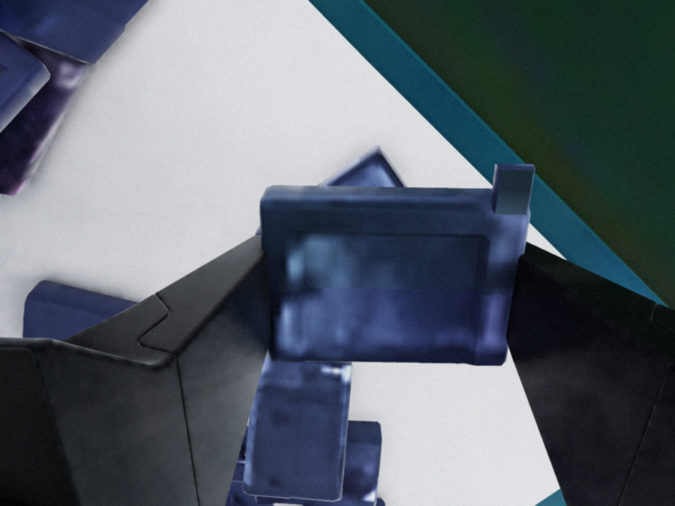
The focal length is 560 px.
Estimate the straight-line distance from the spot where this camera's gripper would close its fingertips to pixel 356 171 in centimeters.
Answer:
5.6

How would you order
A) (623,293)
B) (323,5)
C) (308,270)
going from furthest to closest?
1. (323,5)
2. (308,270)
3. (623,293)

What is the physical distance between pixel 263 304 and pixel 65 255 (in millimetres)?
121

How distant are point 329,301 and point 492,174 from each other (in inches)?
3.79

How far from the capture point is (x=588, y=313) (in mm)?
76

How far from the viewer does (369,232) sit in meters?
0.097

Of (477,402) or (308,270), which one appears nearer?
(308,270)

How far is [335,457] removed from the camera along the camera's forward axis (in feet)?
0.618

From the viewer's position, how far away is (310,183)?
17.8 centimetres

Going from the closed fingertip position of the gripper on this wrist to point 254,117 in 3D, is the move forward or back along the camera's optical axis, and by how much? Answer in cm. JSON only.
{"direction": "forward", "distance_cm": 5.7}

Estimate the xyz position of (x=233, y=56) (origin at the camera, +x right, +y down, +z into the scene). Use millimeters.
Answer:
(-30, -57, 163)

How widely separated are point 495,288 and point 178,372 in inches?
2.38

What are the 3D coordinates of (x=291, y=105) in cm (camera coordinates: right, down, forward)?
(-1.4, -4.4, 16.9)

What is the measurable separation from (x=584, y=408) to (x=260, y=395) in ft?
0.422

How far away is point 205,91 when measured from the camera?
0.549 ft

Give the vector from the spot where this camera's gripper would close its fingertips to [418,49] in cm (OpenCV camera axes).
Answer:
(1.6, -6.4, 5.7)

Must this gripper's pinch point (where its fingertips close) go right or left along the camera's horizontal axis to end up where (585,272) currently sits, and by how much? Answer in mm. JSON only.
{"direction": "right", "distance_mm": 32}

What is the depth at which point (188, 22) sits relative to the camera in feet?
0.524

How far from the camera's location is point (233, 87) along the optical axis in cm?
16.7

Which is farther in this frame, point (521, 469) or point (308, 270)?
point (521, 469)

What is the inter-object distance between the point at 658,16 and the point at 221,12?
0.128 metres

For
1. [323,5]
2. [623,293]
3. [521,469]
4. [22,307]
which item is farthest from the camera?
[521,469]

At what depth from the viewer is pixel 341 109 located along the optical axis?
169 millimetres

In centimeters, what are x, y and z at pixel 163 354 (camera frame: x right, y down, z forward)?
(-1.9, 1.1, 6.1)

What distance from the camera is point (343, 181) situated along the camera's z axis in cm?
16.3

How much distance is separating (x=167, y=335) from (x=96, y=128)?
0.128 meters
